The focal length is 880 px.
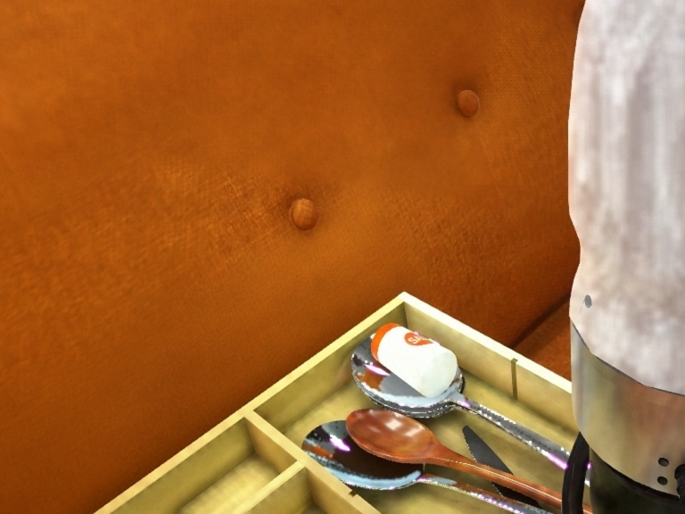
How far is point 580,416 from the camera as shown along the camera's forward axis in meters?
0.32

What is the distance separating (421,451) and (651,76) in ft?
1.19

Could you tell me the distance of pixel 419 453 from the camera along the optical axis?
1.771 feet

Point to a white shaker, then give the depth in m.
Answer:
(408,350), 0.571 m

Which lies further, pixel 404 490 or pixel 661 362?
pixel 404 490

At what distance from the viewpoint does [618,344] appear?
274 millimetres

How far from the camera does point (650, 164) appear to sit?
23.1 centimetres

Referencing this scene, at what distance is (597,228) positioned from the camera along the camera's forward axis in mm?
259

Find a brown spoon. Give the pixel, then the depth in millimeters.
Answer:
(392, 440), 562 millimeters

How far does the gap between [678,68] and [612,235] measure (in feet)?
0.18

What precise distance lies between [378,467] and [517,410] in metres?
0.10

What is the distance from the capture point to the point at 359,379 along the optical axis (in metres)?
0.59

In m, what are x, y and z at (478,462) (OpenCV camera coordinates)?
(0.085, 0.128, 0.545)

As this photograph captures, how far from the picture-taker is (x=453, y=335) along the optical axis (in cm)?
60.8

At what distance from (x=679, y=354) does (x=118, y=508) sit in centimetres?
37.2

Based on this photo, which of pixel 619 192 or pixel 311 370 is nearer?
pixel 619 192

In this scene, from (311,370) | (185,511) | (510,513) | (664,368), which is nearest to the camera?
(664,368)

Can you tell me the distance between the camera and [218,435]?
21.99 inches

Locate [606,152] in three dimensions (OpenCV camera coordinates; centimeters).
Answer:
(7.3, -2.9, 24.2)
